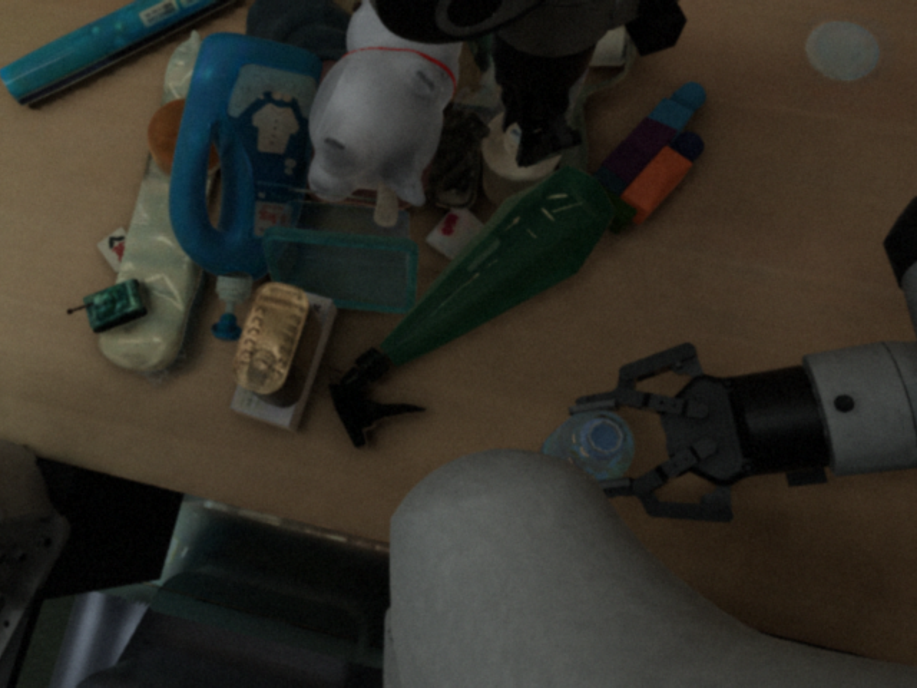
**Question:** From this vantage point, how far off is the blue cylindrical tube at pixel (73, 65)? Answer in a sentence.
**Answer:** I'd say 77.3 centimetres.

**Question:** What does the green spray bottle at pixel (555, 248) measure lengthwise? Answer in a sentence.
**Answer:** It's 20.5 centimetres long.

**Question:** Determine the physical width of the green spray bottle at pixel (555, 248). Answer in a sentence.
**Answer:** I'd estimate 7.9 centimetres.

**Question:** Depth of the white cardboard box at pixel (248, 406) from the viewer? Answer in a sentence.
**Answer:** I'd estimate 64.9 centimetres.

